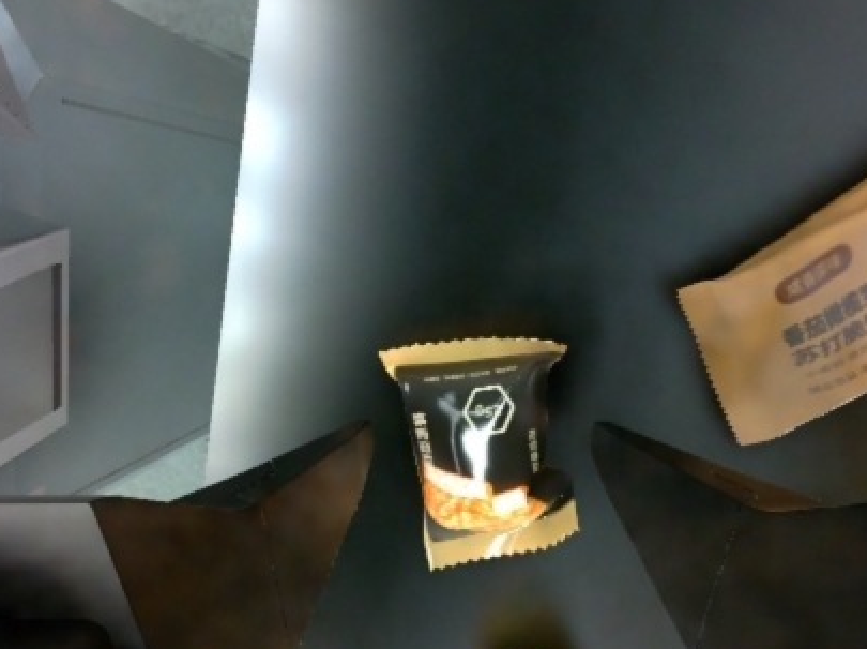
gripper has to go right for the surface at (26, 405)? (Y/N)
N

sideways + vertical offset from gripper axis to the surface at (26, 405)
Left: 29.1 centimetres, down: 3.7 centimetres

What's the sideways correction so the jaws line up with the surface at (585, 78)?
Right: 2.6 centimetres

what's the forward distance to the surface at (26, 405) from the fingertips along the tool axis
11.3 centimetres

